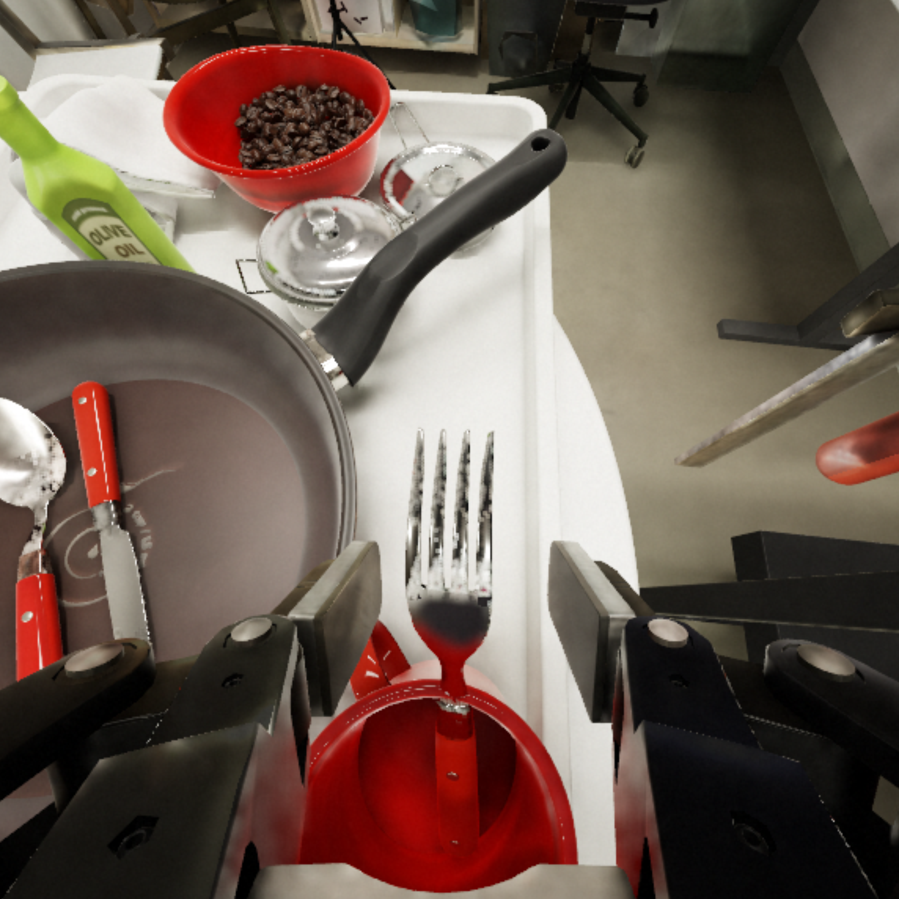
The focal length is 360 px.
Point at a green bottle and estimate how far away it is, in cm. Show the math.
Location: (95, 206)
Edges: (44, 216), (97, 159)
Span in pixels = √((97 − 44)² + (216 − 159)²) = 78 px
Real span ≈ 4.1 cm
Distance = focal length × real span / span in pixels = 360 × 4.1 / 78 = 18.9 cm
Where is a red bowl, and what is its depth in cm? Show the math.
Location: (205, 142)
Edges: (168, 97), (376, 149)
Span in pixels = √((376 − 168)² + (149 − 97)²) = 214 px
Real span ≈ 15.4 cm
Distance = focal length × real span / span in pixels = 360 × 15.4 / 214 = 25.9 cm
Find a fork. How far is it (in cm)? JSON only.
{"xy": [469, 616], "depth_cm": 9.9}
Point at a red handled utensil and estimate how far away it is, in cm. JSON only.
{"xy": [21, 472], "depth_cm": 21.2}
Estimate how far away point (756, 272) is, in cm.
128.8
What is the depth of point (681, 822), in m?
0.026
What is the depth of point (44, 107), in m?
0.313
